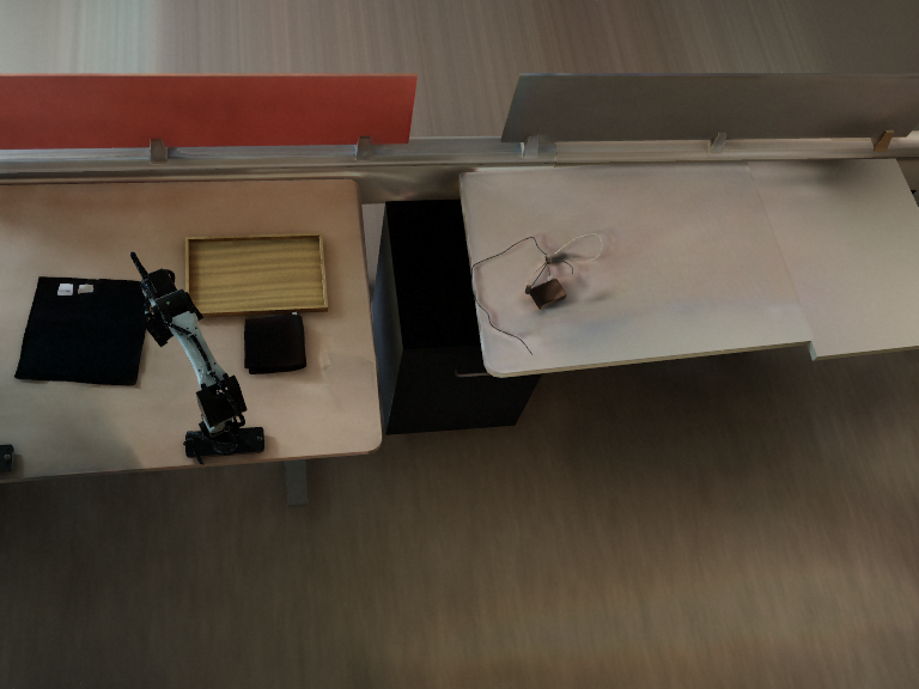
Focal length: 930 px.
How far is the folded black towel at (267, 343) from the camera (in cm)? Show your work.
Actual size: about 16.7 cm
Edges: (244, 346), (305, 340)
Size in the image = sqrt((305 - 244)^2 + (346 - 340)^2) = 61 px
Distance = focal length * actual size / size in the image = 930 * 16.7 / 61 = 254.6 cm
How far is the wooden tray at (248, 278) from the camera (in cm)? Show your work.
Actual size: about 37.4 cm
Edges: (189, 276), (321, 272)
Size in the image = sqrt((321 - 189)^2 + (276 - 272)^2) = 132 px
Distance = focal length * actual size / size in the image = 930 * 37.4 / 132 = 263.5 cm
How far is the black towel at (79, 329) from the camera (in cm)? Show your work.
Actual size: about 31.0 cm
Edges: (26, 326), (144, 334)
Size in the image = sqrt((144 - 26)^2 + (334 - 326)^2) = 118 px
Distance = focal length * actual size / size in the image = 930 * 31.0 / 118 = 244.3 cm
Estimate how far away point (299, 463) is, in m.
3.192
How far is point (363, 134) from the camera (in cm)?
280.6
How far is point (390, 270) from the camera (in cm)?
286.1
